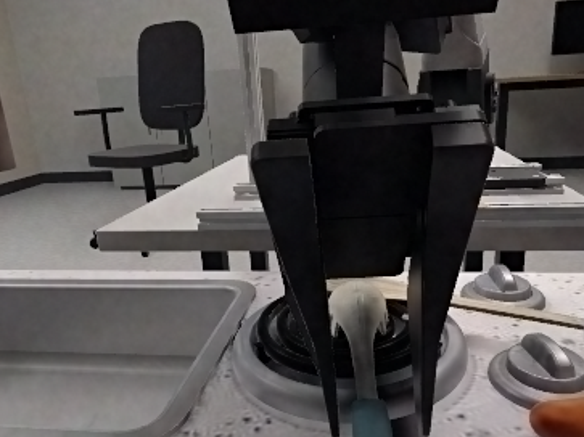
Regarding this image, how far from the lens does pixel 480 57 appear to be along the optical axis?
1.615 ft

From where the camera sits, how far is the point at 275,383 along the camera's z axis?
229 millimetres

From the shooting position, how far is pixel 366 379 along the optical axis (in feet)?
0.655

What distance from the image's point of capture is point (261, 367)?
0.794 ft

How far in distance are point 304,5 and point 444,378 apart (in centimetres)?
17.7

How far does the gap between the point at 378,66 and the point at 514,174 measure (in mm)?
448

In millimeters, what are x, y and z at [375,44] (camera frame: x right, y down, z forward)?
(34, -70, 189)

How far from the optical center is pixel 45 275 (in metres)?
0.424

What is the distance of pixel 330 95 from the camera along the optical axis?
21.7 cm

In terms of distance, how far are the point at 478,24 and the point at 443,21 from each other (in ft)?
0.844

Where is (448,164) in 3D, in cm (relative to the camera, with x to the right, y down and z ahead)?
(5.3, -1.8, 15.9)

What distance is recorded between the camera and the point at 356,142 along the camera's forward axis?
170 millimetres

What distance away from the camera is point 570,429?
17.4cm

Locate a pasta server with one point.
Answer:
[346, 310]

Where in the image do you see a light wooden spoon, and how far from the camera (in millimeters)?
(549, 318), 249 millimeters
